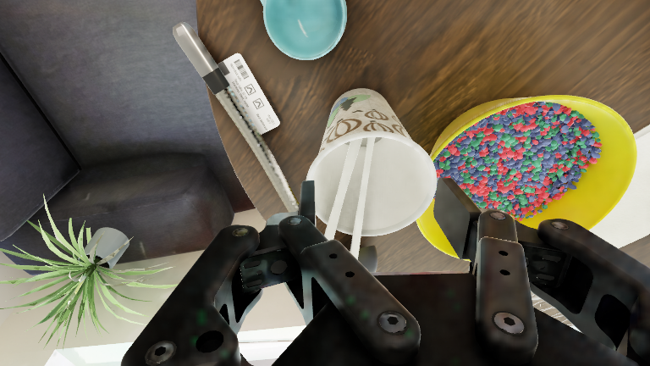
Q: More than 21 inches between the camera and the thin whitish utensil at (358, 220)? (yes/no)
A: no
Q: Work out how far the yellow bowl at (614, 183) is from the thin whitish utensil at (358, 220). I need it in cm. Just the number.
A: 22.6
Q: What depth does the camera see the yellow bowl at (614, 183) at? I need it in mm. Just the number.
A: 291
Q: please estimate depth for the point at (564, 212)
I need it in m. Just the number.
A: 0.329
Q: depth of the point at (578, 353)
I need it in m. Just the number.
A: 0.075
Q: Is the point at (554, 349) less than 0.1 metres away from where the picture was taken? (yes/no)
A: yes
